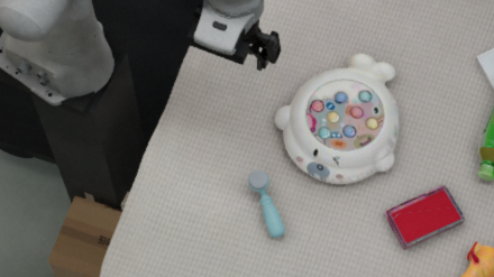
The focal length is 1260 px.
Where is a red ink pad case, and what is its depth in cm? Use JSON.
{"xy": [413, 220], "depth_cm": 226.4}
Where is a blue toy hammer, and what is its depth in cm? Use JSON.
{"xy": [258, 178], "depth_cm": 223.5}
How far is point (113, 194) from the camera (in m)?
2.76
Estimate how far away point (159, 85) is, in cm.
299.7
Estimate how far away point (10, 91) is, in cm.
298.9
